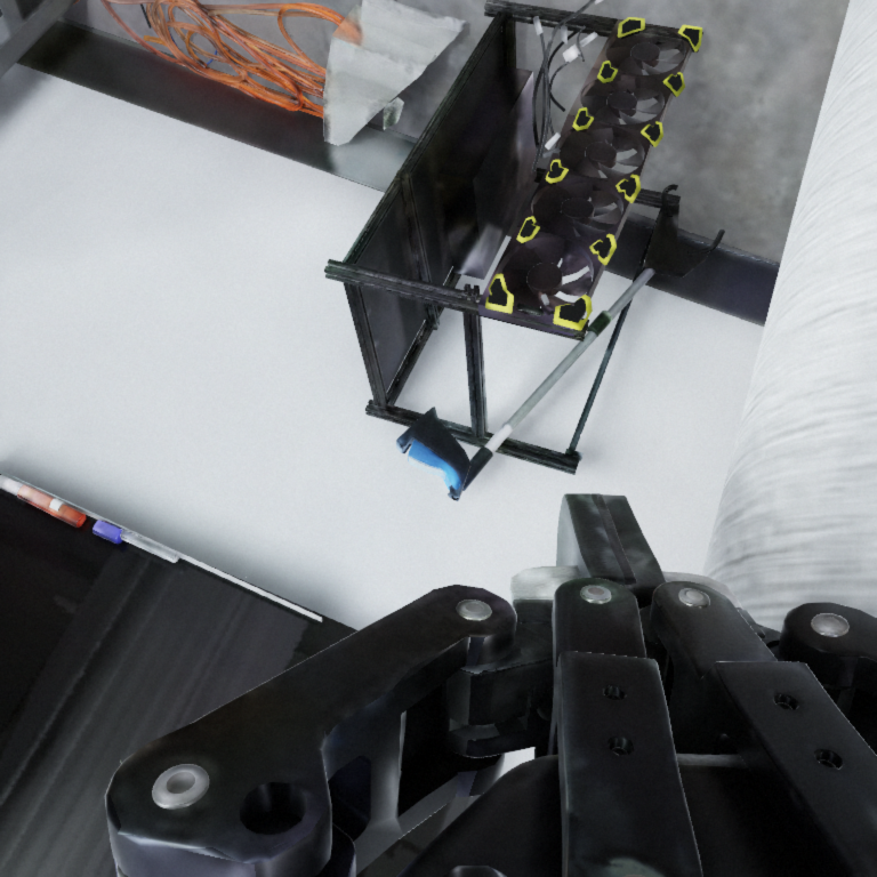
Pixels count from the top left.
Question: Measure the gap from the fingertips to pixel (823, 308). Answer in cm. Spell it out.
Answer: Eight centimetres.

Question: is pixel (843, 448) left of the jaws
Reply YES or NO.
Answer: NO.

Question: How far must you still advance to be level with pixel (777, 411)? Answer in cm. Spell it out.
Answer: Three centimetres.

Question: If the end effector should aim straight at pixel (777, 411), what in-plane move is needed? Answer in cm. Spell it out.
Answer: Right by four centimetres, up by two centimetres.

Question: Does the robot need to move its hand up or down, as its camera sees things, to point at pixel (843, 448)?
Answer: Up.

